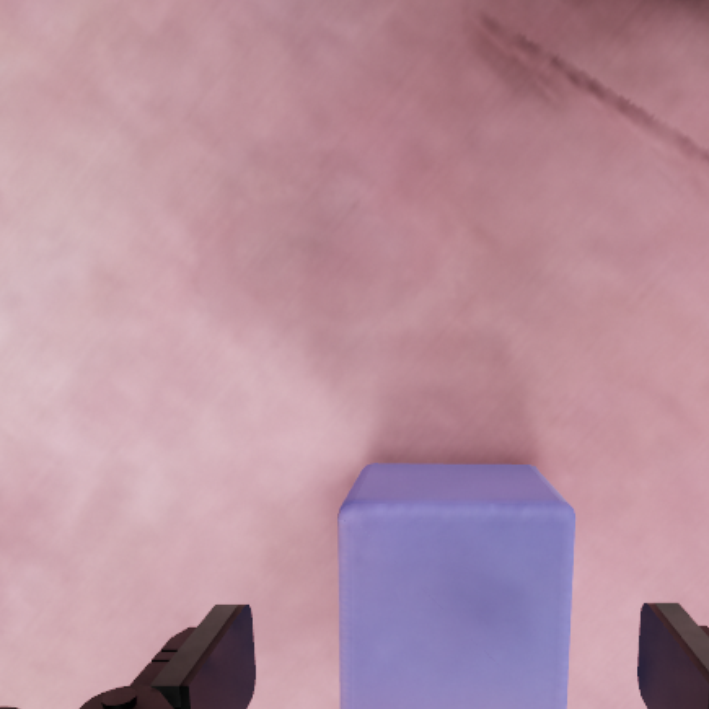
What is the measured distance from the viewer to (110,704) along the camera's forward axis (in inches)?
3.83

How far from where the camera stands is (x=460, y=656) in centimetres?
18.2

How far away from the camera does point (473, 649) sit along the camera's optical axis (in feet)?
0.60

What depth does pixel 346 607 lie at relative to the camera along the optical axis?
0.19 m

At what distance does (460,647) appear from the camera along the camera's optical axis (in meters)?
0.18

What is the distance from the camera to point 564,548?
180 mm

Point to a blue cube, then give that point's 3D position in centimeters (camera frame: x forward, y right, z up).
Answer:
(499, 585), at (18.2, 4.2, -6.7)

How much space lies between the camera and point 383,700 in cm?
18.5

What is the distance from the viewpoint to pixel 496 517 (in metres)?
0.18
